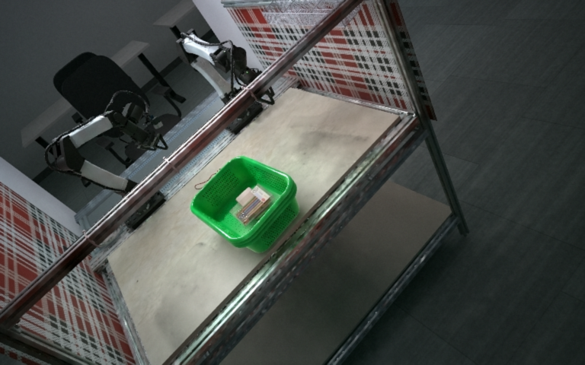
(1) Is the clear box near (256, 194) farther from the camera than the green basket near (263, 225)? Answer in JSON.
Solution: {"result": true}
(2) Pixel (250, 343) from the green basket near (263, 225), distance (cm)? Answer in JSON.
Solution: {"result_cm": 86}
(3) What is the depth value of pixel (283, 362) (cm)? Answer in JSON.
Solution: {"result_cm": 162}
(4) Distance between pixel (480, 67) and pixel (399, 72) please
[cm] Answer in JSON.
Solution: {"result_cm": 156}
